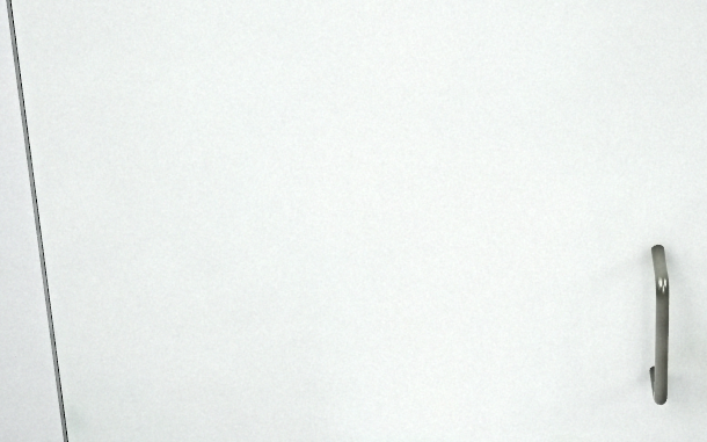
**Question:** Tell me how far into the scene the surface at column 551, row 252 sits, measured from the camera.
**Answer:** 2.3 m.

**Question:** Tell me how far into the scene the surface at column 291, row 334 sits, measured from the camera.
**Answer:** 2.4 m.

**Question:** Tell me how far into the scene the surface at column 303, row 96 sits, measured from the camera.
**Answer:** 2.3 m.

